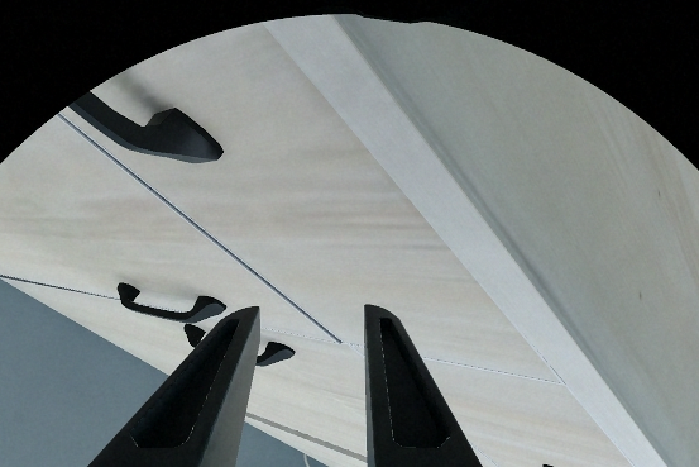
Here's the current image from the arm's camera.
The gap from the gripper tips to pixel <221, 72> is around 7.3cm.
The distance separating pixel <357, 101> from the fingertips is 5.5cm.
The lateral and vertical move bringing the gripper in line with pixel <640, 352> is 13.5cm to the right and 6.8cm down.
Projected onto the approach axis, the distance from the fingertips to pixel <640, 352> comes to 9.0cm.
